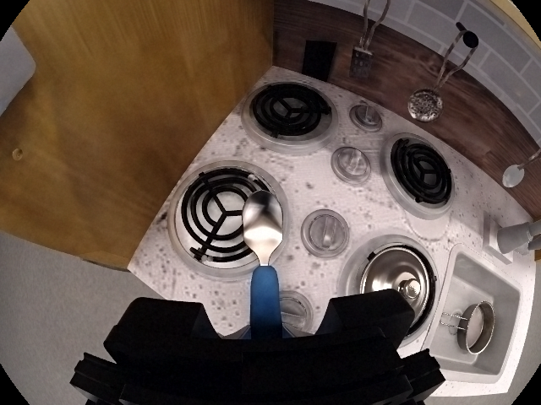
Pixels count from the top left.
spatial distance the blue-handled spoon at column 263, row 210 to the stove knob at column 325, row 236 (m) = 0.080
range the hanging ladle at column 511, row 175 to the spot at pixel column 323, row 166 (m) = 0.325
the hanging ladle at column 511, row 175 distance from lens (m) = 0.186
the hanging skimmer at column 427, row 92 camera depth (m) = 0.191
